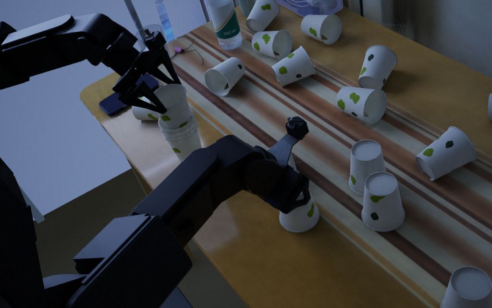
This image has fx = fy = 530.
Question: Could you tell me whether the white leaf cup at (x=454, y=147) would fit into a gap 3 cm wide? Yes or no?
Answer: no

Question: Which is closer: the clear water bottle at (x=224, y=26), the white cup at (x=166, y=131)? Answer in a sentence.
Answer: Measured from the camera, the closer of the clear water bottle at (x=224, y=26) and the white cup at (x=166, y=131) is the white cup.

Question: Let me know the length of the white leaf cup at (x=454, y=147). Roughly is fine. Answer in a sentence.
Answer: In real life, the white leaf cup at (x=454, y=147) is about 9 cm long.

